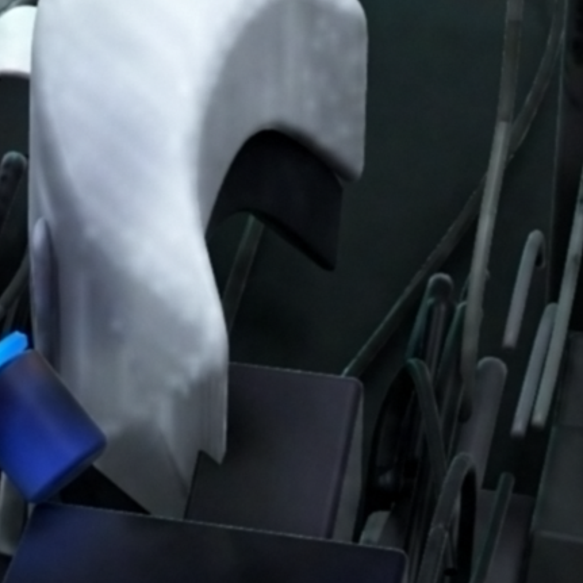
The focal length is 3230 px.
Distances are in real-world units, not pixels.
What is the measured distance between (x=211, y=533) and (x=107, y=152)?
127 millimetres

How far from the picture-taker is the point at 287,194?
1.094m

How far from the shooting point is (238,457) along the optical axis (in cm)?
95.8

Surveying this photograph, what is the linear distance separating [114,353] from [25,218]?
218mm

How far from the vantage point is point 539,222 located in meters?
1.201

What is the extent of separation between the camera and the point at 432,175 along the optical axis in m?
1.225

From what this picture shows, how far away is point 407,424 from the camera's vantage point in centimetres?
104.8

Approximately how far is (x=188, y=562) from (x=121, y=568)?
1.9 cm

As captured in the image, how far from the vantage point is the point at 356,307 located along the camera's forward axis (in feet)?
3.803

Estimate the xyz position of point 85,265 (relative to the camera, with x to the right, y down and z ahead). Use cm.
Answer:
(-6.1, -0.8, 96.7)

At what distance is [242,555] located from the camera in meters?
0.915

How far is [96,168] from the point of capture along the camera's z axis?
38.21 inches

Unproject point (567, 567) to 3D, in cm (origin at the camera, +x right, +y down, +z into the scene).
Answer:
(8.5, 8.5, 100.0)

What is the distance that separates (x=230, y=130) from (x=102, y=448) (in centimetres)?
14.7
